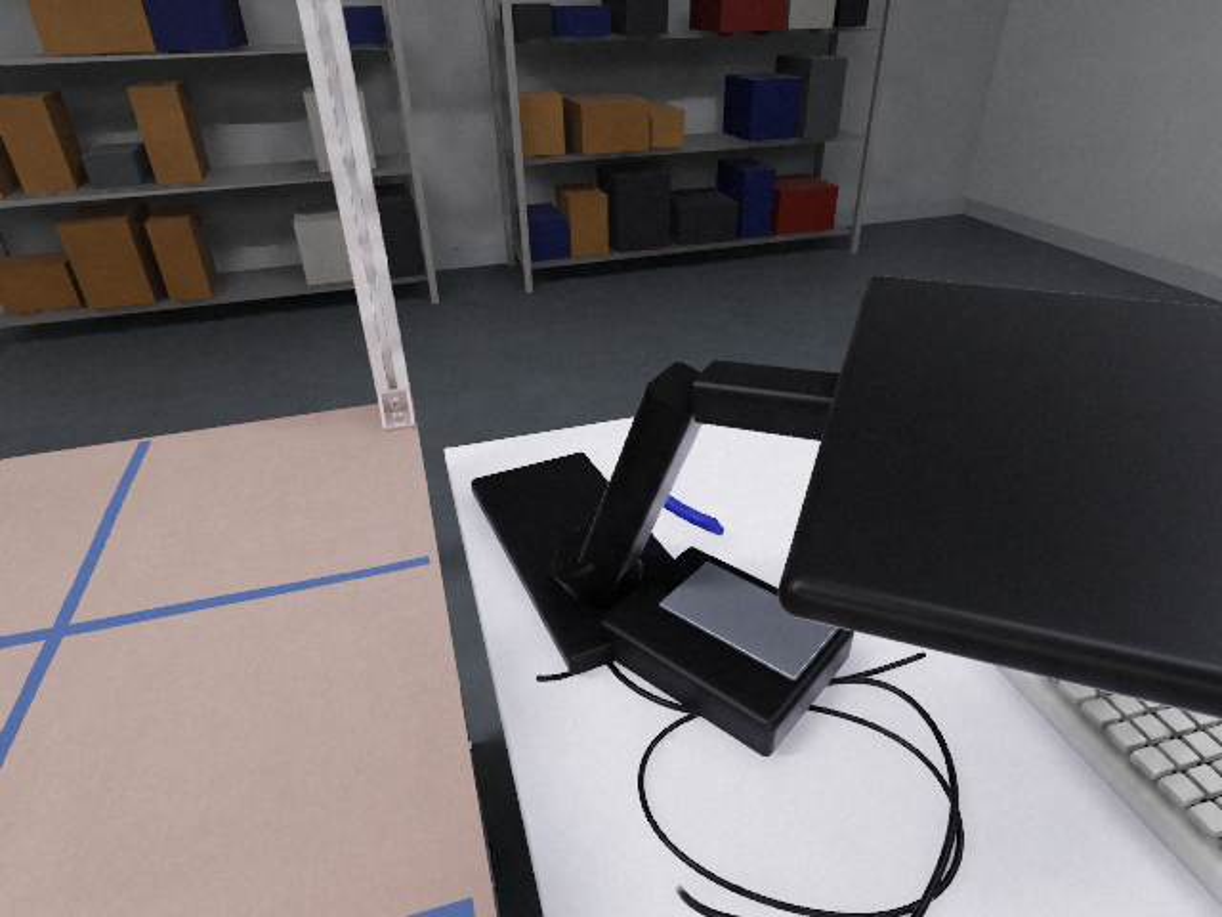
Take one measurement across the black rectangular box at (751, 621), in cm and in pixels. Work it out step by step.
True size: about 11.4 cm
Edge pixels: (681, 584), (816, 655)
Size in pixels = sqrt((816 - 681)^2 + (655 - 584)^2) = 153 px
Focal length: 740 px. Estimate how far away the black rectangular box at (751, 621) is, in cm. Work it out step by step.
Distance from the camera = focal length * true size / size in pixels = 740 * 11.4 / 153 = 55.1 cm
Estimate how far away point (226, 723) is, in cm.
40.4
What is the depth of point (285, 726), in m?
0.401
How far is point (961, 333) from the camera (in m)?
0.440
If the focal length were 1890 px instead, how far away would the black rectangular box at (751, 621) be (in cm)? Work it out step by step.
Distance from the camera = focal length * true size / size in pixels = 1890 * 11.4 / 153 = 140.8 cm
